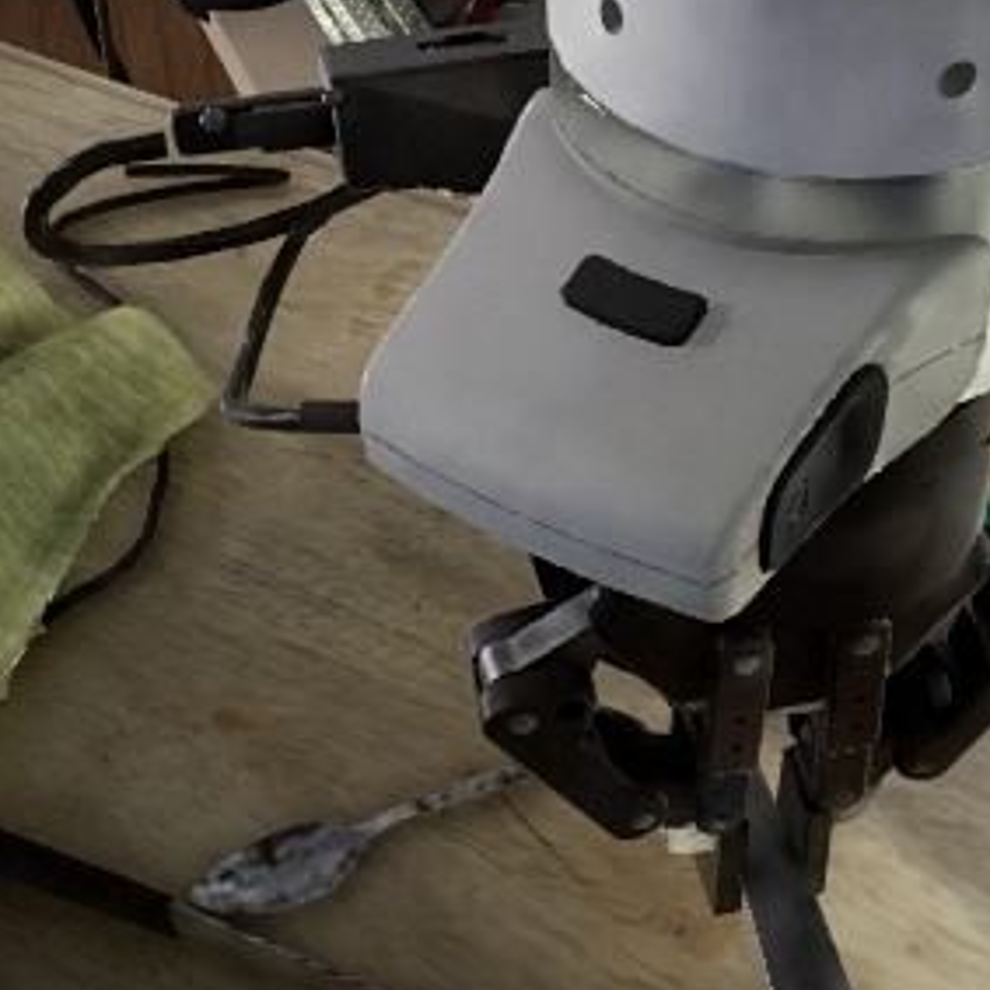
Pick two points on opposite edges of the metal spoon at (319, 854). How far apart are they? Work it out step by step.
Real size ≈ 8.8 cm
Edge pixels: (210, 909), (475, 776)
Apparent size = √((475 − 210)² + (909 − 776)²) = 297 px
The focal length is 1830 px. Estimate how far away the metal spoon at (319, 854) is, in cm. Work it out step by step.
Distance = focal length × real size / apparent size = 1830 × 8.8 / 297 = 54.2 cm
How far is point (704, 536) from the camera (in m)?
0.24
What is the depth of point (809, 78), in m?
0.24
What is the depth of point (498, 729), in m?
0.37
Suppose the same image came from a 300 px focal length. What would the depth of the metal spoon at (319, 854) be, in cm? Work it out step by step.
Distance = focal length × real size / apparent size = 300 × 8.8 / 297 = 8.9 cm
